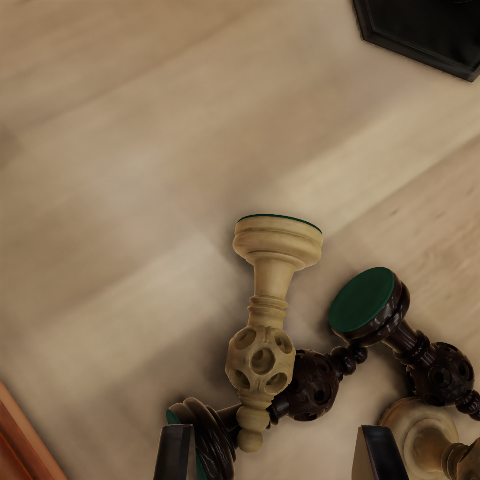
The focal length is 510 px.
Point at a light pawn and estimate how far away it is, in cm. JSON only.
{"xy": [265, 355], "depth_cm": 14.4}
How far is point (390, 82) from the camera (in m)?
0.196
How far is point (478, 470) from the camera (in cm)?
13.8
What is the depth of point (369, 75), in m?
0.193
